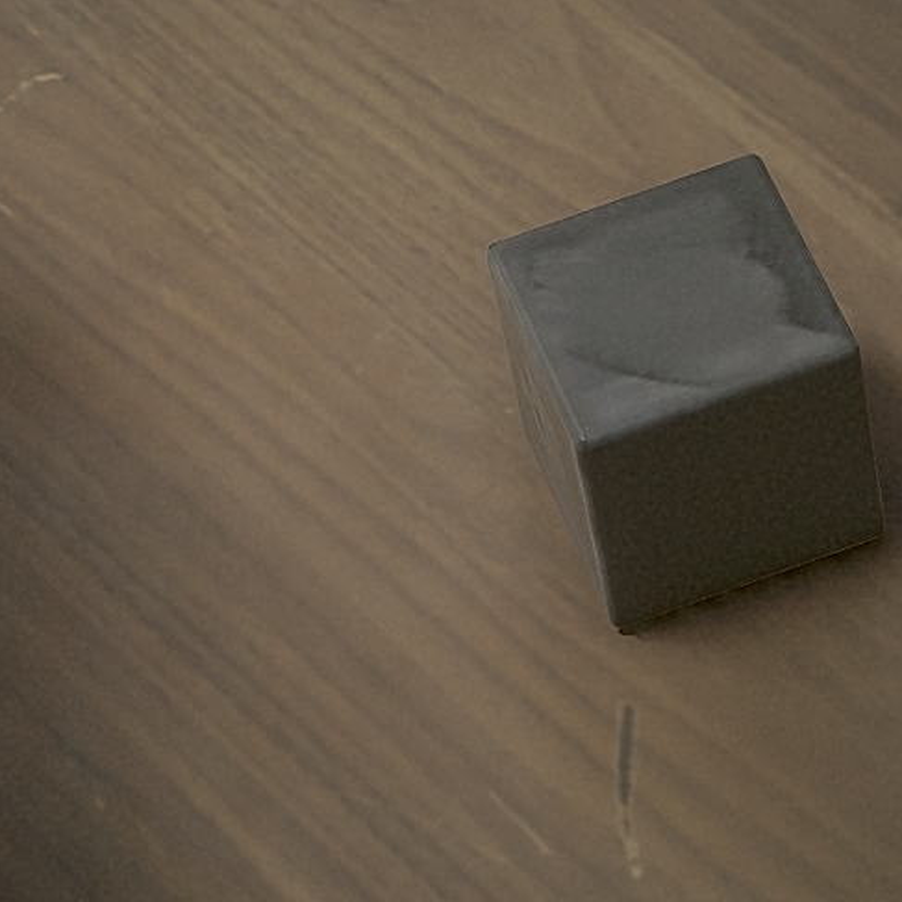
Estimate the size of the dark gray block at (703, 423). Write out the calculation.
Actual size: about 7.4 cm
Edges: (623, 198), (759, 579)
Size in the image = sqrt((759 - 623)^2 + (579 - 198)^2) = 405 px
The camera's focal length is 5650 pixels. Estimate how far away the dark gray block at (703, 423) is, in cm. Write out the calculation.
Depth = focal length * actual size / size in the image = 5650 * 7.4 / 405 = 103.2 cm
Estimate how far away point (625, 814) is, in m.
1.006
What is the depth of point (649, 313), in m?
1.010
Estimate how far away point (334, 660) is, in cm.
103.9
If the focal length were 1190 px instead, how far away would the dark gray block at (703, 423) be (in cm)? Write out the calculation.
Depth = focal length * actual size / size in the image = 1190 * 7.4 / 405 = 21.7 cm
